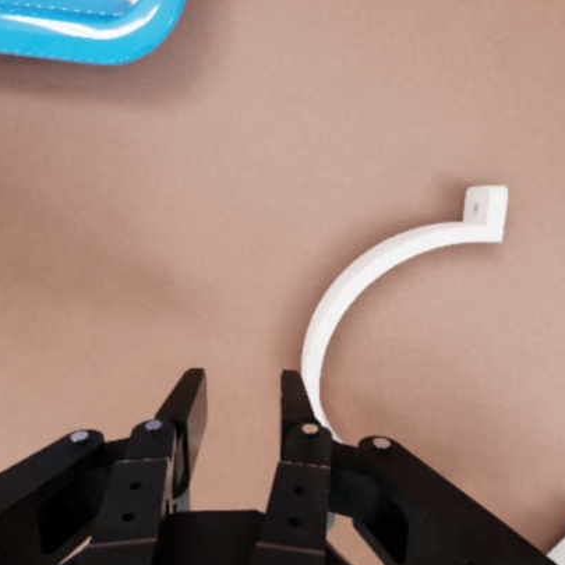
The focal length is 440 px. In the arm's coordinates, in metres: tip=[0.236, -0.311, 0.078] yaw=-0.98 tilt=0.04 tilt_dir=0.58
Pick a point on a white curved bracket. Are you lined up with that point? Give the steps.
White curved bracket: pixel (328, 310)
Going straight down, the gripper lands at: (253, 332)
Error right in the picture ≈ 0.038 m
Error up in the picture ≈ 0.020 m
Picture right, in the arm's axes = (cos(yaw), sin(yaw)) = (cos(-0.98), sin(-0.98)) = (0.557, -0.830)
Picture up, in the arm's axes = (-sin(yaw), cos(yaw)) = (0.830, 0.557)
Move = error right × picture right + error up × picture up = 0.038 × (0.557, -0.830) + 0.020 × (0.830, 0.557) = (0.038, -0.020) m
Goal = tip + move = (0.236, -0.311) + (0.038, -0.020) = (0.274, -0.331) m
Length of the move = √(0.038² + (-0.020)²) = 0.043 m
Lined up (within 0.02 m)? 0.043 ≥ 0.02, so no
